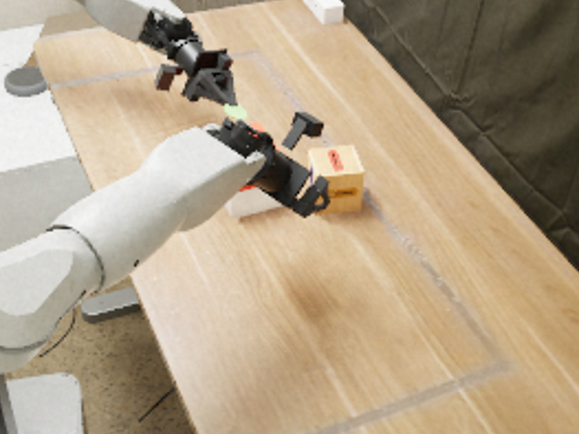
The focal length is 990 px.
(1) Quick sanity check: the spot at pixel column 5, row 239 more than 200cm out from the camera?
[1] Yes
[2] No
Solution: 1
(2) If you measured from the camera, would the spot at pixel column 124, row 254 or the spot at pixel column 108, row 413 be closer?
[1] the spot at pixel column 124, row 254
[2] the spot at pixel column 108, row 413
Solution: 1
(3) Where along the depth axis is the spot at pixel column 377, row 309, counting from the camera?
[1] 43cm
[2] 83cm
[3] 302cm
[4] 158cm
Solution: 4
(4) Distance between the spot at pixel column 5, row 239 and the spot at pixel column 377, row 309 please
[1] 325cm
[2] 166cm
[3] 1245cm
[4] 636cm
Solution: 2
(5) Could you estimate how far the spot at pixel column 139, row 430 is from the camera?
[1] 247cm
[2] 355cm
Solution: 1
(6) Can you tell how far the spot at pixel column 164, row 170 is from the camera?
[1] 125cm
[2] 65cm
[3] 34cm
Solution: 1
(7) Please report the distance between the lens and the spot at pixel column 318, row 80.
[1] 444cm
[2] 940cm
[3] 210cm
[4] 1989cm
Solution: 3
(8) Give an estimate of the distance between the spot at pixel column 318, row 80 and the spot at pixel column 139, row 430.
[1] 99cm
[2] 62cm
Solution: 1
